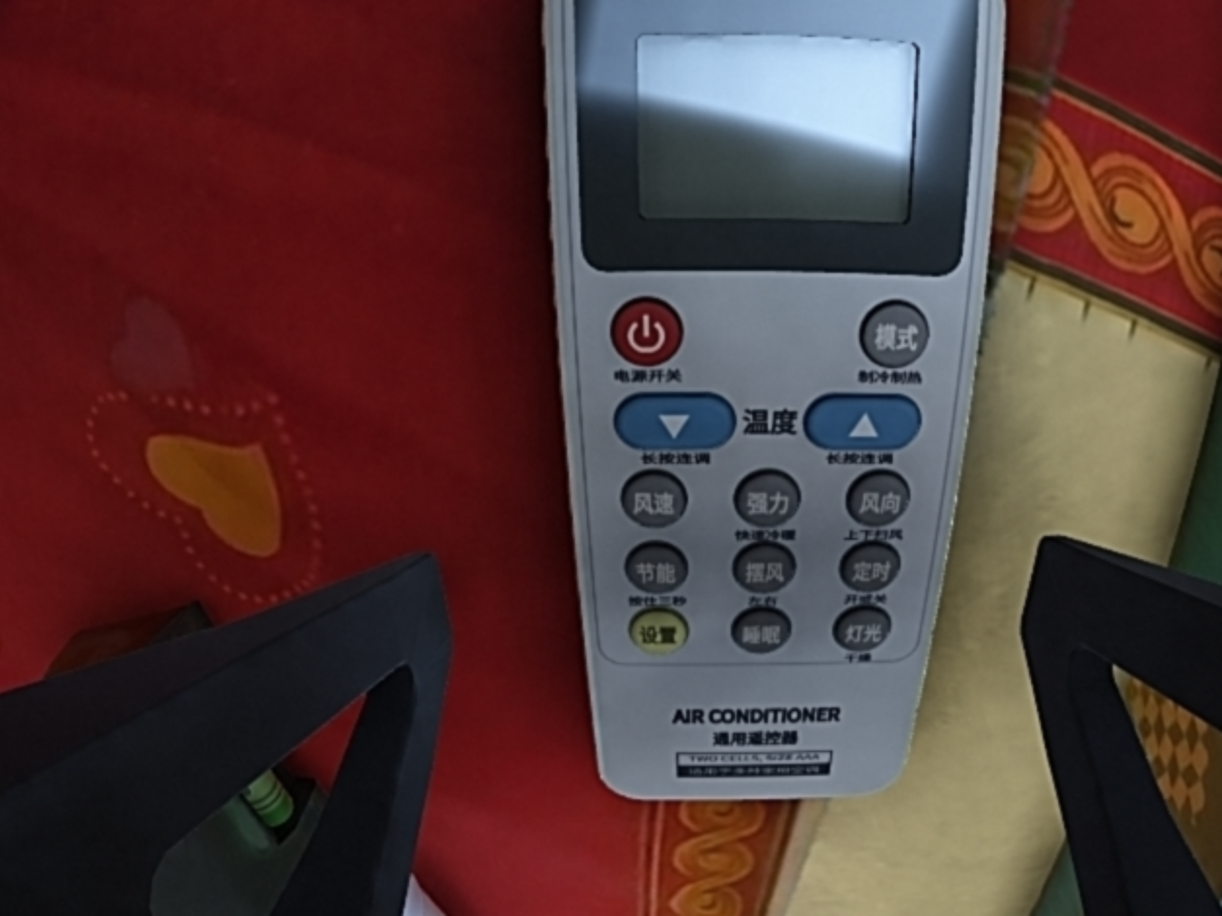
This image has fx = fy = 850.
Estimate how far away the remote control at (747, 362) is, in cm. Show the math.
Physical size ≈ 5.3 cm
Edge pixels: (557, 362), (976, 362)
Apparent size = 976 - 557 = 419 px
Distance from the camera = focal length * physical size / apparent size = 850 * 5.3 / 419 = 10.8 cm
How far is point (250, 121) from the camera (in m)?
0.10
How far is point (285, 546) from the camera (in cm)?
13.5
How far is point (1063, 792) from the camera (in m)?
0.09
